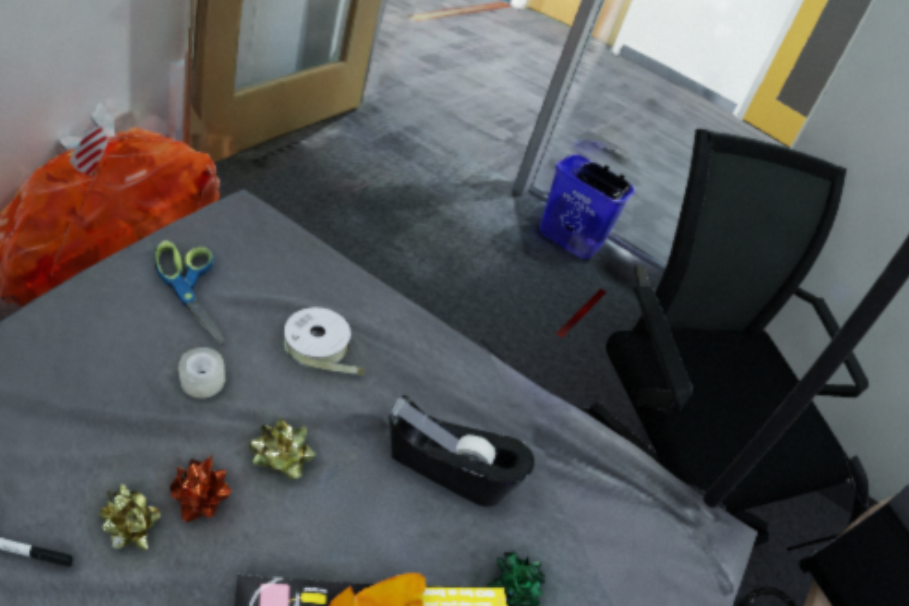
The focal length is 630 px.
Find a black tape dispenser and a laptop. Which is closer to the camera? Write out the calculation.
Black tape dispenser: at (433, 440), depth ≈ 65.7 cm
Laptop: at (906, 584), depth ≈ 76.5 cm
Depths: 65.7 < 76.5
Closer to the camera: black tape dispenser
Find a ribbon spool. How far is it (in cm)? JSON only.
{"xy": [315, 340], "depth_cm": 73.2}
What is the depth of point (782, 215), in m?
1.32
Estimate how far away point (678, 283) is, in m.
1.29
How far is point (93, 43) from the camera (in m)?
1.47
